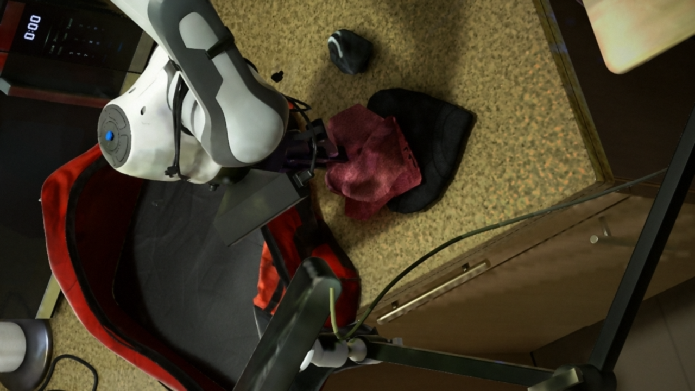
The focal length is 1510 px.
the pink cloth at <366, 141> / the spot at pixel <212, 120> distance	37 cm.
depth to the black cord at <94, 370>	231 cm.
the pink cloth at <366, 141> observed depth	189 cm.
